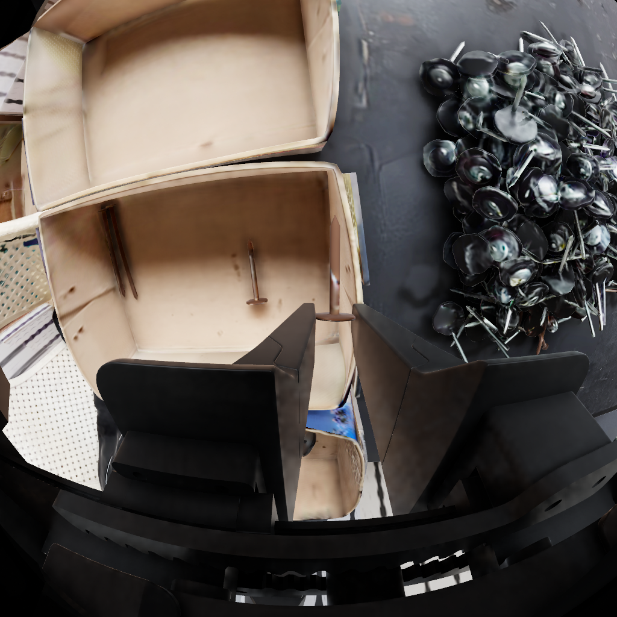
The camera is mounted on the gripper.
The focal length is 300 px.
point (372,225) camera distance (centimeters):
19
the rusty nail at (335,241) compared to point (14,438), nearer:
rusty nail at (335,241)
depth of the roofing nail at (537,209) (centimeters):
14
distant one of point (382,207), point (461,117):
point (382,207)
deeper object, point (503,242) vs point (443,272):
point (443,272)
